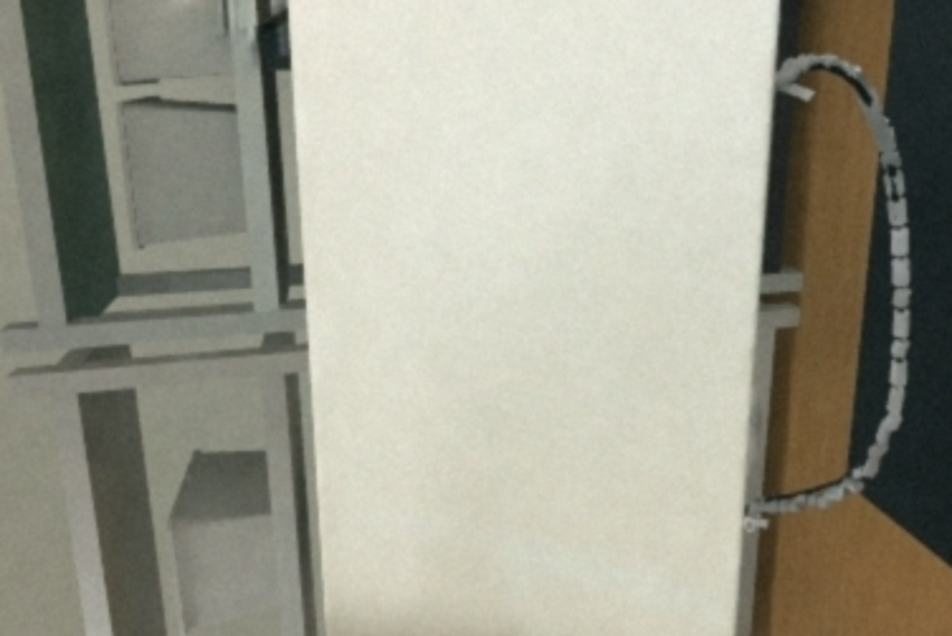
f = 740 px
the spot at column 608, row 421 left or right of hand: Right.
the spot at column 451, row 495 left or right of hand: Left.
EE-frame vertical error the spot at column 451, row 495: 1.8 cm up.
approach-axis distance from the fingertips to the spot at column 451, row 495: 0.6 cm.
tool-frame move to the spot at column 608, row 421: 1.0 cm right; 2.9 cm up; 0.6 cm forward.
